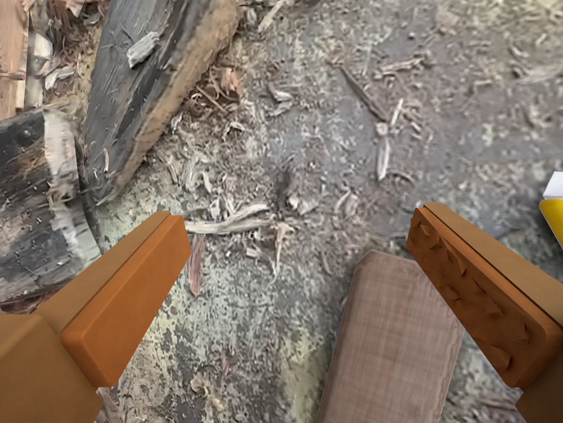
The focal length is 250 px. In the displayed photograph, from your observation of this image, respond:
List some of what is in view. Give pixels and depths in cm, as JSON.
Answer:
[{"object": "wood shavings", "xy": [225, 86], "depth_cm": 16.4}]

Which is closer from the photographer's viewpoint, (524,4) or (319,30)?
(524,4)

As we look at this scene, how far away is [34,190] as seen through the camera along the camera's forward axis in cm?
17.5

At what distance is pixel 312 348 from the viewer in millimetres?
138

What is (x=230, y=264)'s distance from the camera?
16.0 centimetres

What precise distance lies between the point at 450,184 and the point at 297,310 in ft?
0.340

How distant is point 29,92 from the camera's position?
23.2 centimetres

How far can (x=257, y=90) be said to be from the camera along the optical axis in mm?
159

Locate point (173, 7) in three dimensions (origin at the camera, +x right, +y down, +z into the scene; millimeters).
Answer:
(-66, -124, 150)

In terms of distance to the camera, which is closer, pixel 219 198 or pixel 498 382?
pixel 498 382

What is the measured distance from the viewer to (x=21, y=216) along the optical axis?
0.583 feet

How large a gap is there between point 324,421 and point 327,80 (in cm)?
17.8

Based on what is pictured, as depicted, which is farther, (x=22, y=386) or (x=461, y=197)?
(x=461, y=197)

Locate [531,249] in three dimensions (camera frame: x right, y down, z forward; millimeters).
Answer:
(109, 17, 106)

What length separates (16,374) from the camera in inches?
1.07

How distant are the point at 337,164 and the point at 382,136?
0.089 ft

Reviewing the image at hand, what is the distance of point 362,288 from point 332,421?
0.065 meters

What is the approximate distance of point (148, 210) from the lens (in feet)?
0.606
